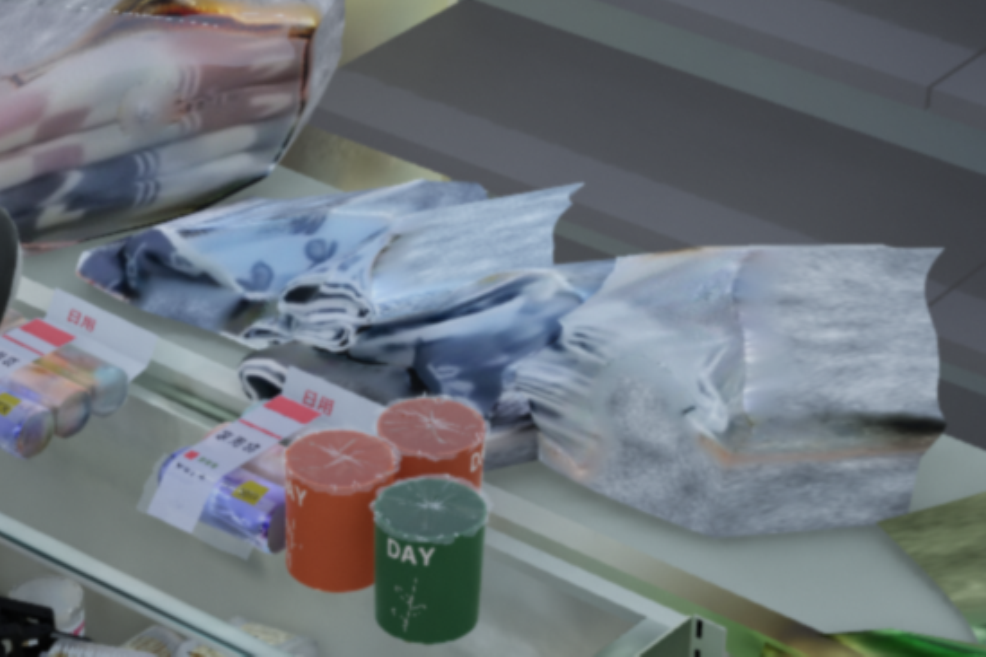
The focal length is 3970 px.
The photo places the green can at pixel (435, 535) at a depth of nine feet.
